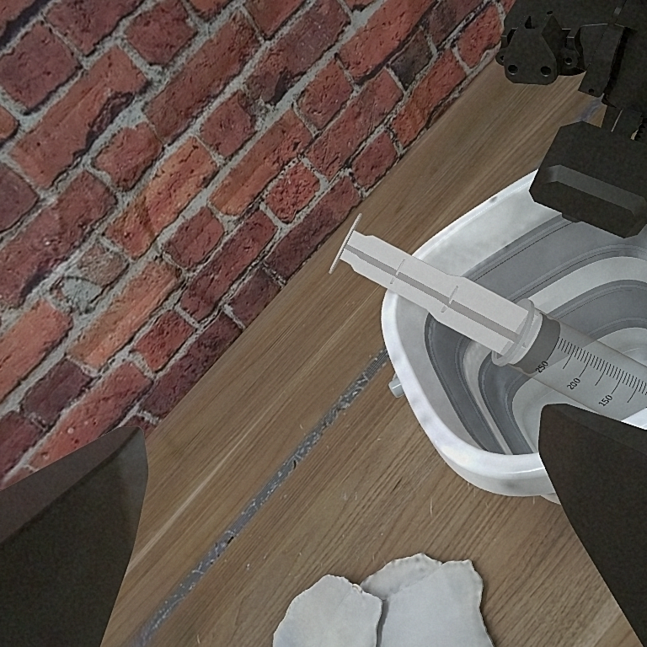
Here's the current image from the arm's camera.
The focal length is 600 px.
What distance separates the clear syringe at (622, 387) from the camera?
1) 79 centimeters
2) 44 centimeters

2)

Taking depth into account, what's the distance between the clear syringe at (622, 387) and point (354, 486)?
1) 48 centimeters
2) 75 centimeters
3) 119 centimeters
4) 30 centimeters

4)

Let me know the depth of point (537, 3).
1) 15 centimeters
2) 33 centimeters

2)

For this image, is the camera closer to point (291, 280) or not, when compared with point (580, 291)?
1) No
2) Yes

1)

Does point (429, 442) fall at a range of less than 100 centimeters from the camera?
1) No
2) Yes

2)

